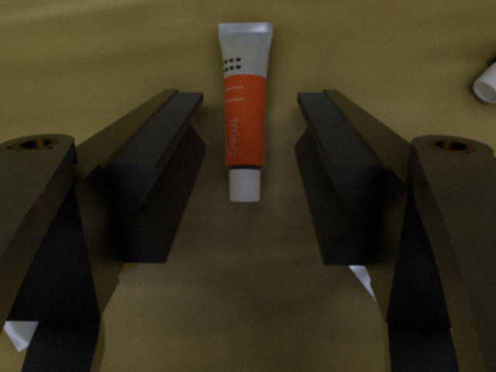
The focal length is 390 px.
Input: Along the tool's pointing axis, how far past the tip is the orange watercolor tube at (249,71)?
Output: Roughly 2.0 centimeters ahead of the tips.
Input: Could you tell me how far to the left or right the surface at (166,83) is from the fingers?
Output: Roughly 3.2 centimeters left for the surface at (166,83).
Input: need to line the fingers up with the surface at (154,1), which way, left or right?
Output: From what I can see, left.
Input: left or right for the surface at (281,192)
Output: The answer is right.
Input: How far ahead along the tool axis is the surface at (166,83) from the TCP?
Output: 2.9 centimeters ahead.
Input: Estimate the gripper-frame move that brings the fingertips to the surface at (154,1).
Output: Go 3.7 centimeters left, 3.5 centimeters up and 4.4 centimeters forward.
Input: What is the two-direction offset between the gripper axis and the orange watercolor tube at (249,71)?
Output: Go 0.1 centimeters left and 1.3 centimeters up.
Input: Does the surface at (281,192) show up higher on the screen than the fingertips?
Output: No.
